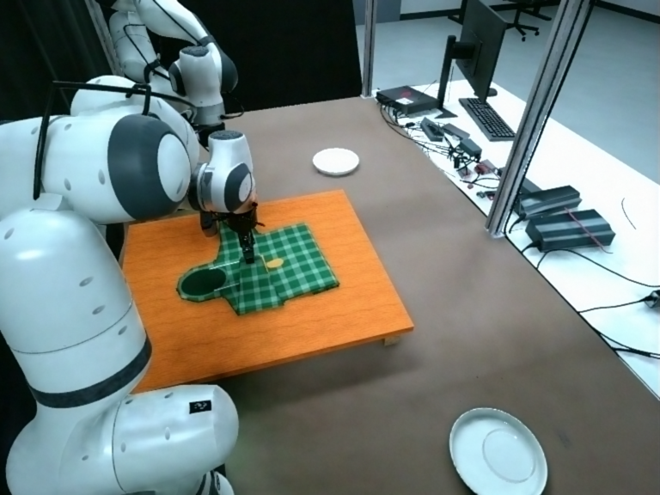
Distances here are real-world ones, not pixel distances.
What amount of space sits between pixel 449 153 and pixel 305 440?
1.276m

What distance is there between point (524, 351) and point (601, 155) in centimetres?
115.5

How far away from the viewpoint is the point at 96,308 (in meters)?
0.356

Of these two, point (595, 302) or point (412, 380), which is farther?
point (595, 302)

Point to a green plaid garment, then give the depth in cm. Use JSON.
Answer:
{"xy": [251, 284], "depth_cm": 101.1}

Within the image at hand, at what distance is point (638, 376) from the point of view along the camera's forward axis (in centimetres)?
92.2

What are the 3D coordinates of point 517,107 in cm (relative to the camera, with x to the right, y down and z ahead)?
(96.0, -71.4, 201.0)

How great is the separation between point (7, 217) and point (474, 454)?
2.817 ft

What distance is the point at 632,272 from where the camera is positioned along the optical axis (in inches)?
45.95

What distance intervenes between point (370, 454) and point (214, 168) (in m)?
0.654

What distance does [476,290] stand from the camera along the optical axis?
3.675 feet

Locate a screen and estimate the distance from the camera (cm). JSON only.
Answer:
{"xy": [487, 39], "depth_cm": 166.2}

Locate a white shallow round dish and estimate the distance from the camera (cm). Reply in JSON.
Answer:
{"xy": [504, 455], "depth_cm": 79.3}

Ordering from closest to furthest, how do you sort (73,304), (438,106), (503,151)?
(73,304)
(503,151)
(438,106)

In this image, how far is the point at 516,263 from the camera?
3.922 feet

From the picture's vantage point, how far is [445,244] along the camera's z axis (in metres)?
1.261

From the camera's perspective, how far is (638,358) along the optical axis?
3.149 feet

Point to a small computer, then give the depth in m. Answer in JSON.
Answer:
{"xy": [405, 100], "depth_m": 1.957}

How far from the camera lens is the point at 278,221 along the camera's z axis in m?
1.215

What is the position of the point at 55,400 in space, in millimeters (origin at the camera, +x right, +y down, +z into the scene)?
(-259, 145, 371)
